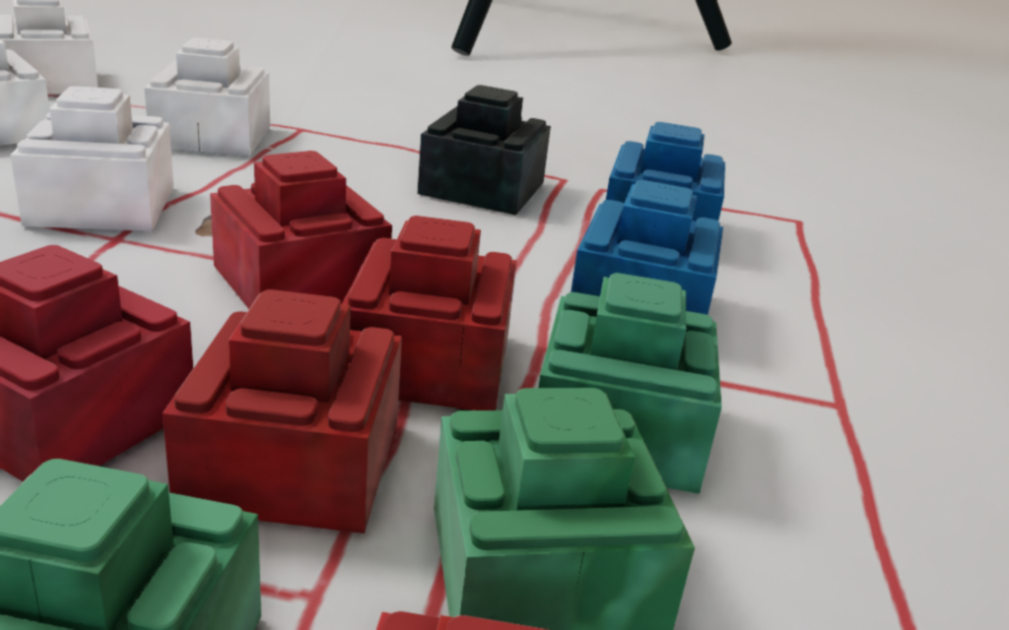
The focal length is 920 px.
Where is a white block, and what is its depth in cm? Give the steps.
Location: (100, 167)
Opposite edges: (9, 154), (171, 161)
Size in the image = √((171 - 9)² + (161 - 154)²) = 162 px
Real size ≈ 4.2 cm
Depth = focal length · real size / size in the image = 920 · 4.2 / 162 = 23.9 cm
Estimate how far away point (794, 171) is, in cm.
34.3
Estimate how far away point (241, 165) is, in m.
0.291
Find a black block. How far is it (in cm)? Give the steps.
Location: (486, 137)
Opposite edges: (472, 205), (497, 87)
Size in the image = √((497 - 472)² + (205 - 87)²) = 121 px
Real size ≈ 3.7 cm
Depth = focal length · real size / size in the image = 920 · 3.7 / 121 = 28.1 cm
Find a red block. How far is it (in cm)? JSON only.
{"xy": [287, 412], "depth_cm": 14.2}
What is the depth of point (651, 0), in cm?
65.3
